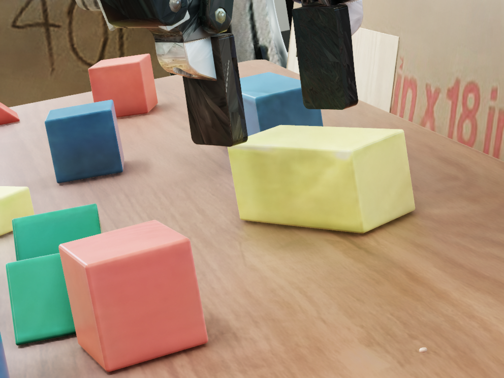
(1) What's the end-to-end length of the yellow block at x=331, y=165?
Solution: 6.6 cm
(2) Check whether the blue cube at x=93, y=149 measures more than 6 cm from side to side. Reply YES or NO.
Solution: NO
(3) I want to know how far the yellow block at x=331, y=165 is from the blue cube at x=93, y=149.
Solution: 18.1 cm
